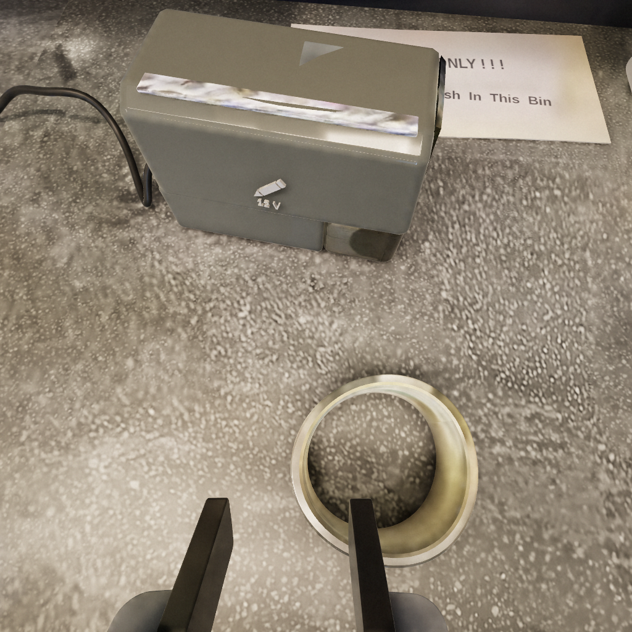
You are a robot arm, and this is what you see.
With respect to the fingers, the electric pencil sharpener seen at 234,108 is located on the left.
Measured along the approach axis, the fingertips are short of pixel 91,373 by 10.8 centimetres.
The gap from the gripper tips to the black power cable is around 23.0 centimetres.
Pointing the TCP at the electric pencil sharpener means moving it in the image up.
In its own frame, the gripper should go toward pixel 98,244 by 14.8 centimetres left and 6.7 centimetres up.
